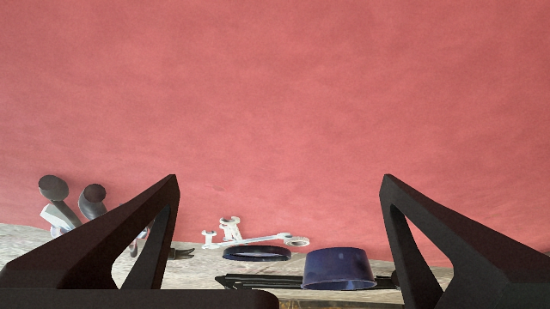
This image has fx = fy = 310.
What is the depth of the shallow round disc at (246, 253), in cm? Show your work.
True span ≈ 12.4 cm
Edges: (222, 253), (291, 253)
Span in pixels = 291 − 222 = 69 px
Distance = focal length × true span ÷ span in pixels = 310 × 12.4 ÷ 69 = 55.7 cm
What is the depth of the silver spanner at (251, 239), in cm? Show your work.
True span ≈ 14.8 cm
Edges: (204, 246), (292, 234)
Span in pixels = √((292 − 204)² + (246 − 234)²) = 89 px
Distance = focal length × true span ÷ span in pixels = 310 × 14.8 ÷ 89 = 51.6 cm
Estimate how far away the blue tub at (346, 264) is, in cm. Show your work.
True span ≈ 12.3 cm
Edges: (304, 268), (371, 268)
Span in pixels = 371 − 304 = 67 px
Distance = focal length × true span ÷ span in pixels = 310 × 12.3 ÷ 67 = 56.9 cm
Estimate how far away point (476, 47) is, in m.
0.180
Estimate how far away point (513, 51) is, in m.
0.182
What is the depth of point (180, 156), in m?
0.290
